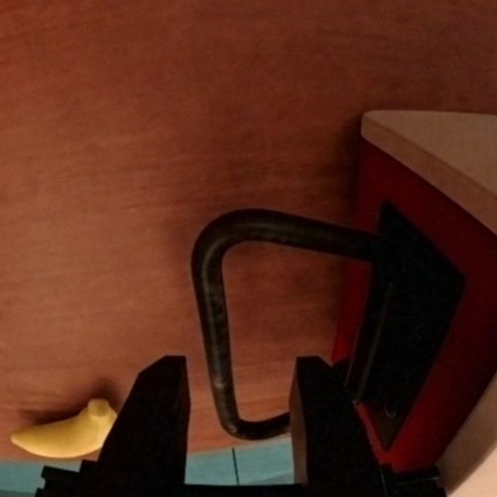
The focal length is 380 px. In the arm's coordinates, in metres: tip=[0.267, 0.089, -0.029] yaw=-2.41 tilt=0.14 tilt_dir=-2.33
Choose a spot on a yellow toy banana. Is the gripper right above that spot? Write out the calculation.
Yellow toy banana: at (61, 435)
Going straight down, the gripper lands at: (222, 283)
Gap right in the picture ≈ -0.093 m
Gap up in the picture ≈ -0.084 m
Picture right, in the arm's axes = (cos(yaw), sin(yaw)) = (cos(-2.41), sin(-2.41)) = (-0.744, -0.668)
Picture up, in the arm's axes = (-sin(yaw), cos(yaw)) = (0.668, -0.744)
Move = gap right × picture right + gap up × picture up = -0.093 × (-0.744, -0.668) + (-0.084) × (0.668, -0.744) = (0.013, 0.125) m
New position = tip + move = (0.267, 0.089) + (0.013, 0.125) = (0.280, 0.214) m
Distance to move = √(0.013² + 0.125²) = 0.126 m
Lined up (within 0.02 m)? 0.126 ≥ 0.02, so no
